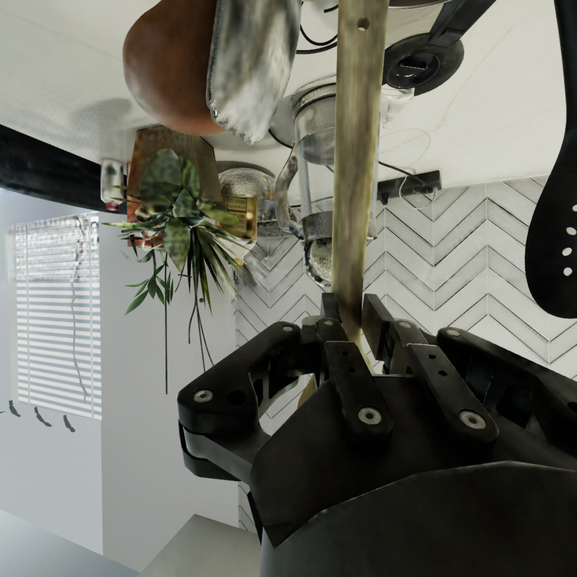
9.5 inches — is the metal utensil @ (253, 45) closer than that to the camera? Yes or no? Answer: yes
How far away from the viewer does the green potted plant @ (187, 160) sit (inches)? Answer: 20.4 inches
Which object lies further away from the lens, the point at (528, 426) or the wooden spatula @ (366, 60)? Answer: the wooden spatula @ (366, 60)
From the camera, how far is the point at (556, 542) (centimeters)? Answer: 3.1 centimeters
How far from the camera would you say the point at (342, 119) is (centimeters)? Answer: 15.6 centimeters
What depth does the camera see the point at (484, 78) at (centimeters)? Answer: 45.3 centimeters
